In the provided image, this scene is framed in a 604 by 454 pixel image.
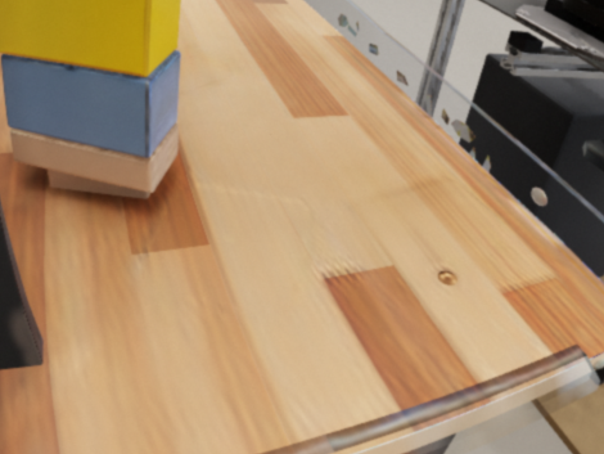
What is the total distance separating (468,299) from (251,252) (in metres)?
0.08

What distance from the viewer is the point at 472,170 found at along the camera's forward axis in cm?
25.8

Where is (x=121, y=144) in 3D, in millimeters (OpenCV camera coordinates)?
(-62, -27, 181)

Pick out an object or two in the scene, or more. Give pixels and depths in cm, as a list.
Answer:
- blue bar (106, 95): 17.0 cm

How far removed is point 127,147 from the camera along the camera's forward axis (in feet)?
0.59

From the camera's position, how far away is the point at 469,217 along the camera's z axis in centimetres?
22.7

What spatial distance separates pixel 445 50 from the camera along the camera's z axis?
0.65 m

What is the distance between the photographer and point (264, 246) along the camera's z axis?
0.20 metres

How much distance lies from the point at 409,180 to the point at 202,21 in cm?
21.4

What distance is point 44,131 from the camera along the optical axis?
18.4cm

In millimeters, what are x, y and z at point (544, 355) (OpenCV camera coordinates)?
(79, 44, 169)

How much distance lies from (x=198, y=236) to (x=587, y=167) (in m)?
0.53

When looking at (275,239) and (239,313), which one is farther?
(275,239)

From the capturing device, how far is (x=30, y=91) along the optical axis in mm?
175

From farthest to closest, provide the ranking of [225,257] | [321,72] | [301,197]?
[321,72] > [301,197] > [225,257]

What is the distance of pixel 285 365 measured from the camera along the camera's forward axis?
15.8cm

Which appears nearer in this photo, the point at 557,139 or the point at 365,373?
the point at 365,373
